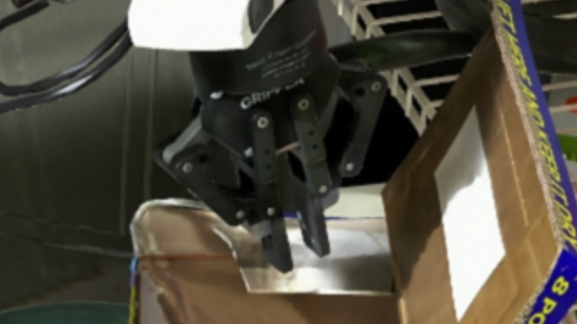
<question>From this vantage point, how far off is the point at x=135, y=254 in feet? Roughly is fine.</question>
<answer>It's roughly 8 feet from the lens.</answer>
<question>Where along the depth axis is the point at x=295, y=244, counting from the camera in feet? Roughly is fine.</question>
<answer>Roughly 7 feet from the viewpoint.</answer>
<question>Check if the point at x=248, y=240 is closer to camera than the point at x=92, y=0.</question>
<answer>yep</answer>
<question>Need depth of the point at x=381, y=305 from the camera. I need it in feet. Roughly is fine.</question>
<answer>Maybe 8 feet.</answer>
<question>Tell me which of the point at x=570, y=53 and the point at x=220, y=41 sits nearer to the lens.</question>
<answer>The point at x=220, y=41, it seems.</answer>
